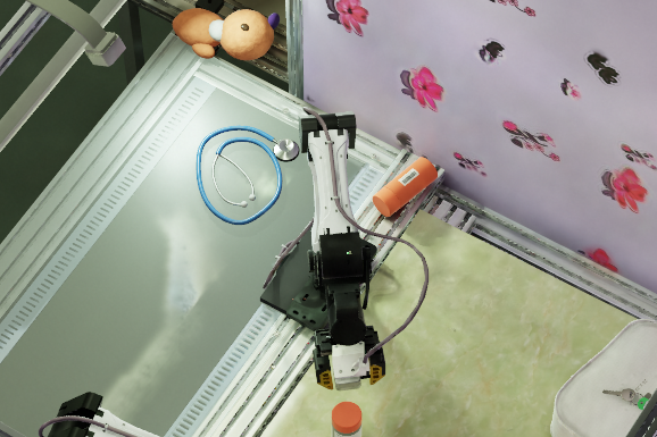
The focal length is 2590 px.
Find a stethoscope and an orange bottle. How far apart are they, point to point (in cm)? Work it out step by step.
Stethoscope: pixel (290, 149), depth: about 468.0 cm
Orange bottle: pixel (407, 188), depth: about 461.2 cm
Gap in the image plane: about 22.2 cm
Depth gap = 468.0 - 461.2 = 6.8 cm
Distance = sqrt(gap in the image plane^2 + depth gap^2) = sqrt(22.2^2 + 6.8^2) = 23.2 cm
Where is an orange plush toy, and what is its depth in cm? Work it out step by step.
Position in the image: (256, 39)
Edge pixels: (176, 33), (273, 35)
Span in the image = sqrt((273 - 176)^2 + (35 - 33)^2) = 97 px
True span: about 18.4 cm
Distance from the camera = focal length * true span / span in the image = 2590 * 18.4 / 97 = 491.3 cm
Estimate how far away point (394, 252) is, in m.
4.597
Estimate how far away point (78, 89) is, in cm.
572.8
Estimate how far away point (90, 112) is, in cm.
569.7
